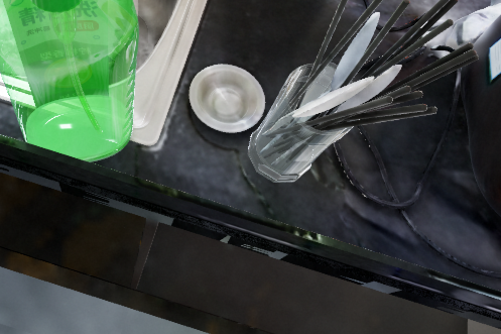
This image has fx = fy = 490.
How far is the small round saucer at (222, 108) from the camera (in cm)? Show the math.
True size ≈ 8.7 cm
Edge pixels: (189, 98), (265, 98)
Size in the image = 265 − 189 = 76 px
Depth = focal length × true size ÷ size in the image = 490 × 8.7 ÷ 76 = 56.1 cm
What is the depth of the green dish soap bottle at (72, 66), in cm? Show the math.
True size ≈ 9.8 cm
Edge pixels: (1, 74), (136, 59)
Size in the image = √((136 − 1)² + (74 − 59)²) = 136 px
Depth = focal length × true size ÷ size in the image = 490 × 9.8 ÷ 136 = 35.3 cm
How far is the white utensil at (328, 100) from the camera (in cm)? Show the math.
True size ≈ 6.1 cm
Edge pixels: (294, 116), (372, 80)
Size in the image = √((372 − 294)² + (116 − 80)²) = 86 px
Depth = focal length × true size ÷ size in the image = 490 × 6.1 ÷ 86 = 34.8 cm
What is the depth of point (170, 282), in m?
1.12
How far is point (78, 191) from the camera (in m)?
0.53
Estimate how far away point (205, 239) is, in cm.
117.4
